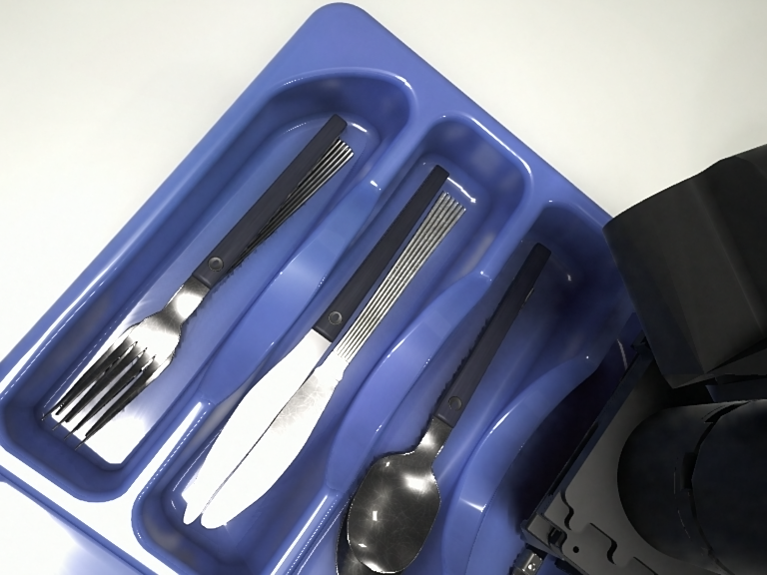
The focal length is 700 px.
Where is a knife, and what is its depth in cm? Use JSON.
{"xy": [276, 385], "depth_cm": 34.3}
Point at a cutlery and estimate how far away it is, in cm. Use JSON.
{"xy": [391, 497], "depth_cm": 34.5}
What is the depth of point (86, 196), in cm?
34.1
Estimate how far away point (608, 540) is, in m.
0.27
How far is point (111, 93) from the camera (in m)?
0.35
